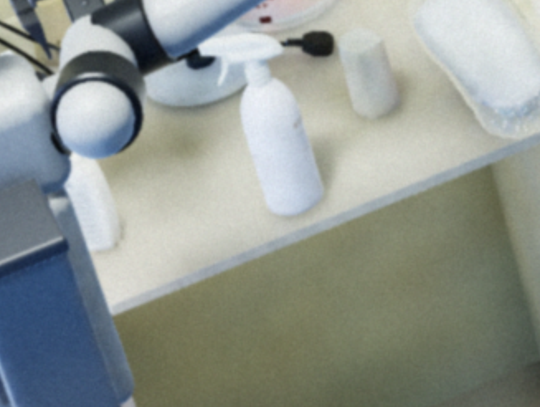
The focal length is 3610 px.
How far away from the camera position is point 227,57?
163.37 inches

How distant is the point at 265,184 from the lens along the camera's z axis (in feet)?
13.90

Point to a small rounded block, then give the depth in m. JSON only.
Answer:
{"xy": [370, 98], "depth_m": 4.347}

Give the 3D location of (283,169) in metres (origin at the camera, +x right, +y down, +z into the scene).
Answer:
(0.015, -0.039, 4.209)

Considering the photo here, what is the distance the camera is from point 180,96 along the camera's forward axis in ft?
14.71

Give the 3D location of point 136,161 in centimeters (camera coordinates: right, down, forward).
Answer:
(-16.4, -5.2, 442.4)

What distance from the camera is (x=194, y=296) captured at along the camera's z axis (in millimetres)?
4997

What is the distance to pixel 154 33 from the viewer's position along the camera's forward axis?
3825mm

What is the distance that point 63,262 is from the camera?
3.64m

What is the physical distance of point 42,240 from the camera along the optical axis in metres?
3.63

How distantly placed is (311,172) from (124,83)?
1.865 ft

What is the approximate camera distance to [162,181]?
4375 millimetres
